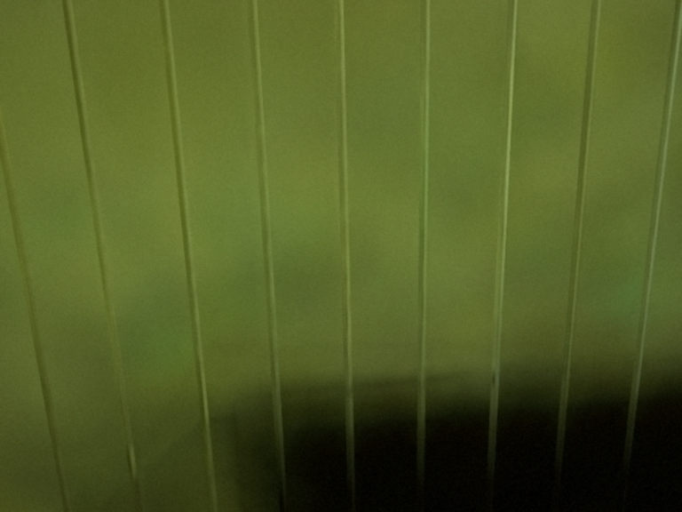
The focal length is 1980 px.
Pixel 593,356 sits 226 cm from the camera.
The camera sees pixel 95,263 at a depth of 209 cm.
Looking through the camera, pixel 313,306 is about 216 cm away.
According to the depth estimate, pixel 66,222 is 205 cm from the camera.
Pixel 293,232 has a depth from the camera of 209 cm.
